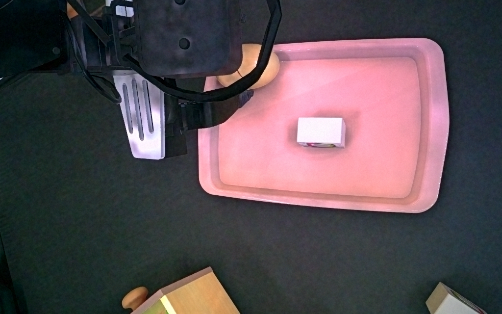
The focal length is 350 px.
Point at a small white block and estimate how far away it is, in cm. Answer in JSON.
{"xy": [325, 136], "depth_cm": 29.3}
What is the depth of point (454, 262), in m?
0.289
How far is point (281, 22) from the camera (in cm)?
35.9
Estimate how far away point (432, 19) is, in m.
0.313
